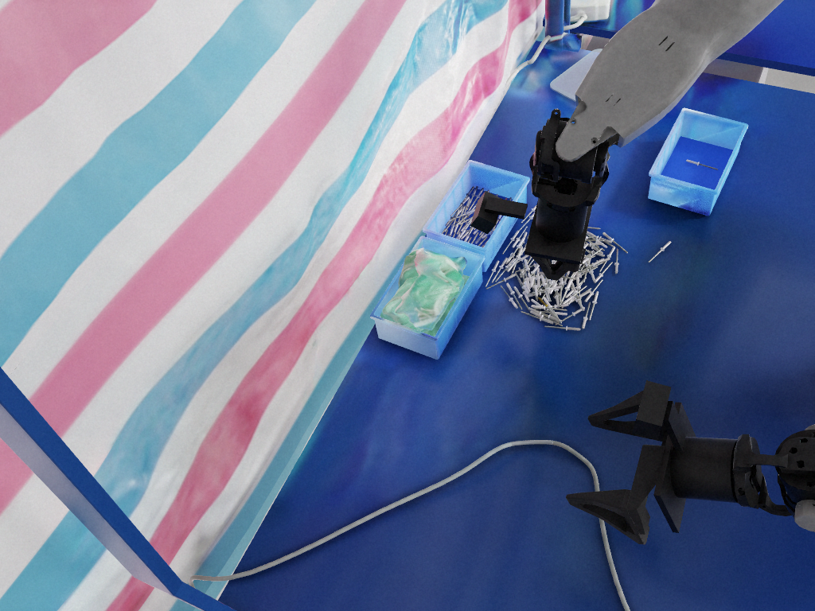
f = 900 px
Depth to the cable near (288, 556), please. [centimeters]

roughly 99.8 centimetres

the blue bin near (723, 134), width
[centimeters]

roughly 9.9 centimetres

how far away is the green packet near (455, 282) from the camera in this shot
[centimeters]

roughly 115.6 centimetres

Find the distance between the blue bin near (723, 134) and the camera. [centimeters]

roughly 130.1 centimetres

